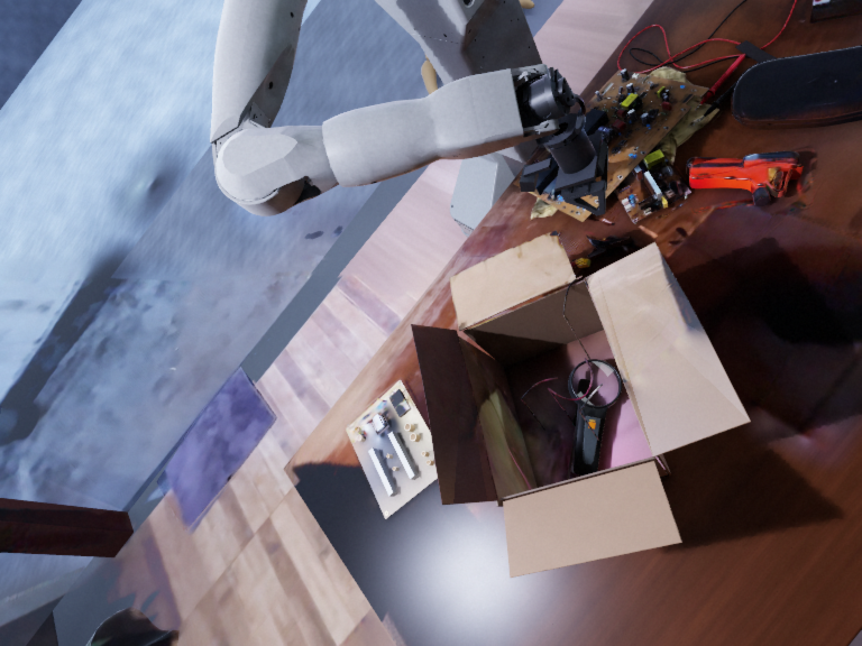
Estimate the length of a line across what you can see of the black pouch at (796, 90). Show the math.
Physical size ≈ 13.1 cm
Edge pixels: (795, 128), (798, 55)
Size in the image = sqrt((798 - 795)^2 + (128 - 55)^2) = 73 px
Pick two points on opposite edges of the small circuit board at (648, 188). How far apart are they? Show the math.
Physical size ≈ 9.8 cm
Edge pixels: (634, 168), (663, 208)
Size in the image = sqrt((663 - 634)^2 + (208 - 168)^2) = 49 px
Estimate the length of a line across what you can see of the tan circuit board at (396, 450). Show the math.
Physical size ≈ 22.1 cm
Edge pixels: (374, 401), (416, 494)
Size in the image = sqrt((416 - 374)^2 + (494 - 401)^2) = 102 px
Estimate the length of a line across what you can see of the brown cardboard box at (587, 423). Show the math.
Physical size ≈ 46.2 cm
Edge pixels: (548, 232), (615, 556)
Size in the image = sqrt((615 - 548)^2 + (556 - 232)^2) = 331 px
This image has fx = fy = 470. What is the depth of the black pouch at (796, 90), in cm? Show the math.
Distance from the camera = focal length * physical size / size in the image = 470 * 13.1 / 73 = 84.3 cm
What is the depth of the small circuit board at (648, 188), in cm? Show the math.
Distance from the camera = focal length * physical size / size in the image = 470 * 9.8 / 49 = 94.0 cm
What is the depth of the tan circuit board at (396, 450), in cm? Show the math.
Distance from the camera = focal length * physical size / size in the image = 470 * 22.1 / 102 = 101.8 cm
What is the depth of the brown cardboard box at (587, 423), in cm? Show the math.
Distance from the camera = focal length * physical size / size in the image = 470 * 46.2 / 331 = 65.6 cm
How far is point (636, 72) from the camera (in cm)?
100.9
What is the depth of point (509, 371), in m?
0.905
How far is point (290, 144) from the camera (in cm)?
65.8
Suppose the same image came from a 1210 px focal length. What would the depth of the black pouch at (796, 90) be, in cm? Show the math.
Distance from the camera = focal length * physical size / size in the image = 1210 * 13.1 / 73 = 217.1 cm
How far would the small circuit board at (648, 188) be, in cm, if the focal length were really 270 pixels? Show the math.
Distance from the camera = focal length * physical size / size in the image = 270 * 9.8 / 49 = 54.0 cm
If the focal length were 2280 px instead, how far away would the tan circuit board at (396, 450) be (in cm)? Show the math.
Distance from the camera = focal length * physical size / size in the image = 2280 * 22.1 / 102 = 494.0 cm
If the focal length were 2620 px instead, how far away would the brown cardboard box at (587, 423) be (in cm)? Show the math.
Distance from the camera = focal length * physical size / size in the image = 2620 * 46.2 / 331 = 365.7 cm
